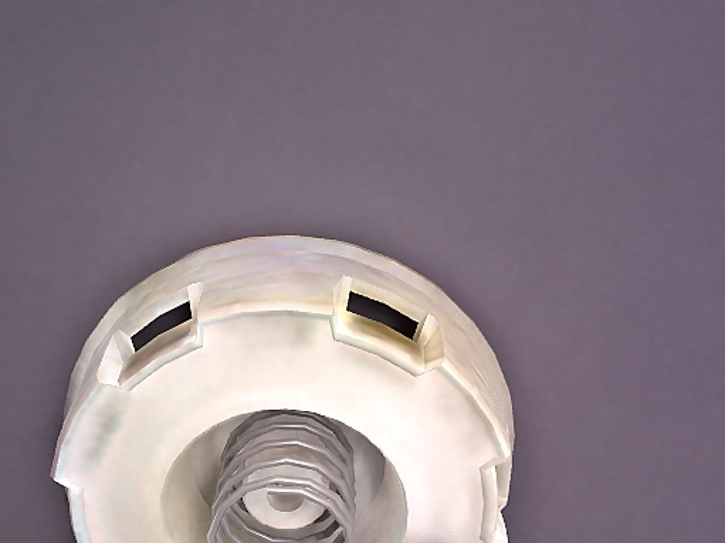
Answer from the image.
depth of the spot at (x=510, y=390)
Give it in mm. 156 millimetres
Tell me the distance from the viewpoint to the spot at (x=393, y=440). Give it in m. 0.137 metres
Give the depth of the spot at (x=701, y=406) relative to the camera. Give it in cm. 15.7 centimetres
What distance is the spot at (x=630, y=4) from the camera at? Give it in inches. 5.3 inches
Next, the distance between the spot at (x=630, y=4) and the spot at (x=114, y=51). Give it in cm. 6.4 centimetres
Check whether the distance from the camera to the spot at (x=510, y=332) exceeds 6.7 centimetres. yep
